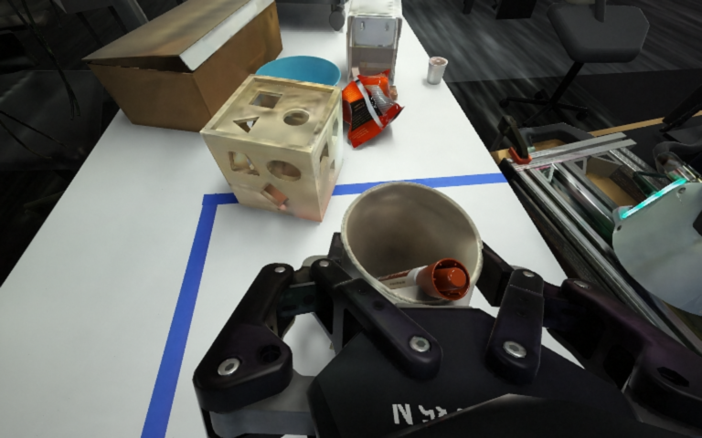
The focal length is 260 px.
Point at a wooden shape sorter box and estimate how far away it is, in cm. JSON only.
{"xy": [281, 168], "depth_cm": 46.9}
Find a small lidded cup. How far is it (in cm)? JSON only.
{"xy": [437, 63], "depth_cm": 61.6}
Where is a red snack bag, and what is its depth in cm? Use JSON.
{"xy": [373, 92], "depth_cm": 49.4}
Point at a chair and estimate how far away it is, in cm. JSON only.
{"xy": [575, 26], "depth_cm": 137.6}
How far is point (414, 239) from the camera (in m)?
0.199
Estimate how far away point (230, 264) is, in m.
0.368
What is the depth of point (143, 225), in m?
0.404
